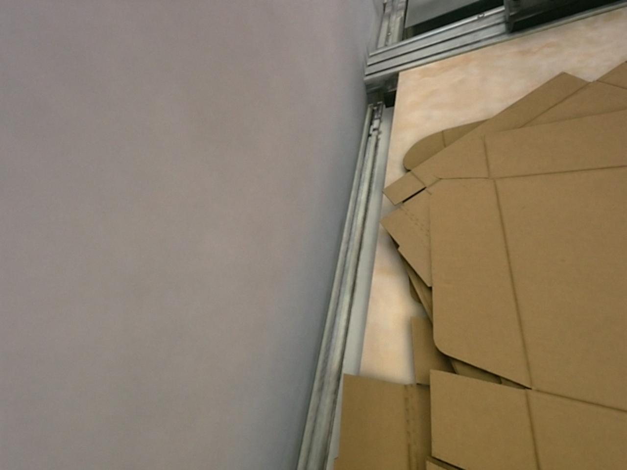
(1) What's the additional depth of the flat brown cardboard sheet at (594, 98) compared with the spot at pixel (250, 11)?
Solution: roughly 0.059 m
(2) Is the gap between the camera and the spot at pixel (262, 95) smaller than 0.33 m? Answer yes or no.
Solution: yes
(3) the spot at pixel (39, 114) or the spot at pixel (294, 7) nearer to camera
Solution: the spot at pixel (39, 114)
